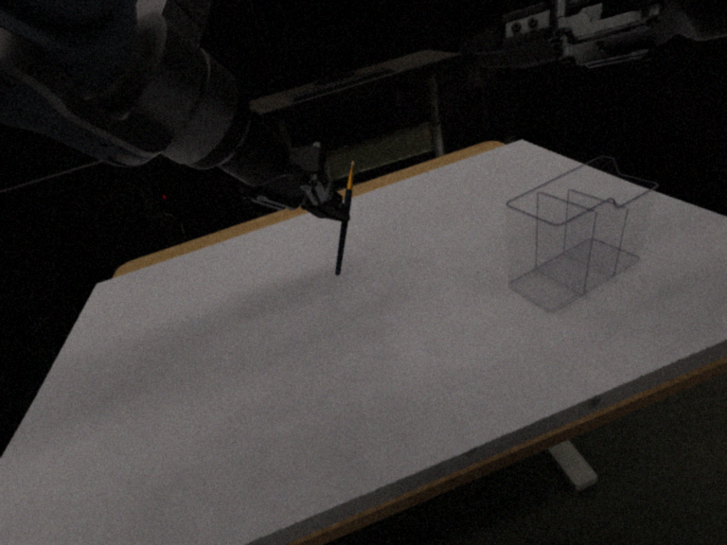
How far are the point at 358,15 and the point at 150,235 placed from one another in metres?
1.300

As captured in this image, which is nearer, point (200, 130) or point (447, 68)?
point (200, 130)

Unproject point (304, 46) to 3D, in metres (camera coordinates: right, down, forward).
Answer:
(-0.258, -0.986, 1.668)

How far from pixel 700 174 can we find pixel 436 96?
1.102 m

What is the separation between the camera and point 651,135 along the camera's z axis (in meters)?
1.491

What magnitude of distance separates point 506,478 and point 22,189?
5.420 ft

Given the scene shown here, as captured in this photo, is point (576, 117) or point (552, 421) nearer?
point (552, 421)

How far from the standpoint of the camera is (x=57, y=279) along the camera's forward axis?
62.57 inches

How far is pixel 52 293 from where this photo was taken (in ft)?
4.539

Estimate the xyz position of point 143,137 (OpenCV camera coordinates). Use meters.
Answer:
(-0.125, -0.077, 0.218)

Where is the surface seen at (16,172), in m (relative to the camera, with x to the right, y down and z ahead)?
(-1.259, -0.362, 1.386)

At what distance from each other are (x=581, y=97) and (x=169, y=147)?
1.872m

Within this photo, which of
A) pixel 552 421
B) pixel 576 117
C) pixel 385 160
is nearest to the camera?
pixel 552 421

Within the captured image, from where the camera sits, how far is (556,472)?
0.879 m

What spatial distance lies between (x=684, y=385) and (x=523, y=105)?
1.529m

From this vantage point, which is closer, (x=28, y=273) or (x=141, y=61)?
(x=141, y=61)

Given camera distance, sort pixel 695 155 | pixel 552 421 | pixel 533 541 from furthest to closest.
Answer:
pixel 695 155
pixel 533 541
pixel 552 421

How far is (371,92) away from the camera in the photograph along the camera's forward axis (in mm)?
1315

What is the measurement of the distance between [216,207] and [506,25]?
2.145 metres

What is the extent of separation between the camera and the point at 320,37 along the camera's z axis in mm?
1663

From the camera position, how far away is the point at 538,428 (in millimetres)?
293

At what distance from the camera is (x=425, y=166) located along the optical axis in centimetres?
78.1

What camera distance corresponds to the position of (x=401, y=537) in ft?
2.764
